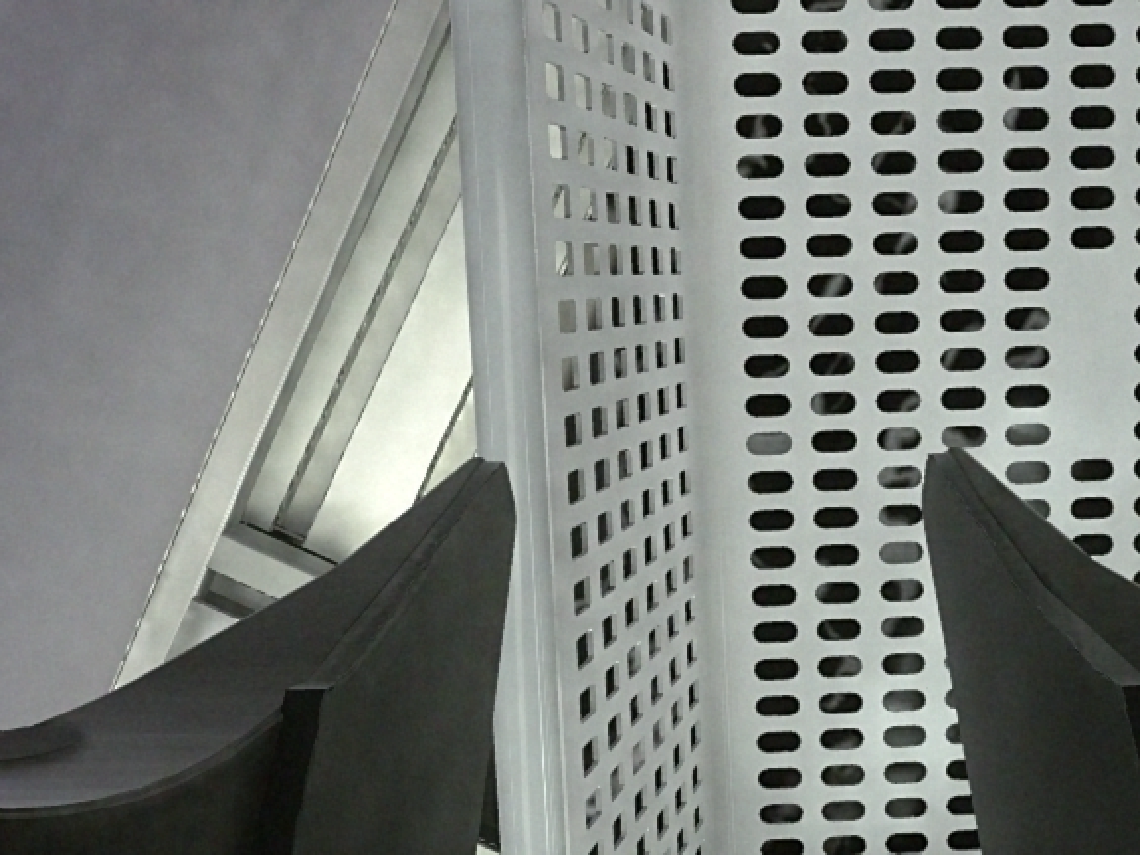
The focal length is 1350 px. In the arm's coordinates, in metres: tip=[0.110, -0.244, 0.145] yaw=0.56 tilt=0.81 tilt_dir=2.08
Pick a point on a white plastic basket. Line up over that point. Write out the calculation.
White plastic basket: pixel (1097, 412)
Where the gripper would land: (704, 326)
Offset right in the image ≈ 0.097 m
Offset up in the image ≈ -0.021 m
Image right, in the arm's axes = (cos(yaw), sin(yaw)) = (cos(0.56), sin(0.56)) = (0.847, 0.531)
Image up, in the arm's axes = (-sin(yaw), cos(yaw)) = (-0.531, 0.847)
Move = offset right × image right + offset up × image up = 0.097 × (0.847, 0.531) + (-0.021) × (-0.531, 0.847) = (0.093, 0.034) m
Target = tip + move = (0.110, -0.244) + (0.093, 0.034) = (0.203, -0.210) m
Length of the move = √(0.093² + 0.034²) = 0.099 m
Already lined up (within 0.02 m)? 0.099 ≥ 0.02, so no
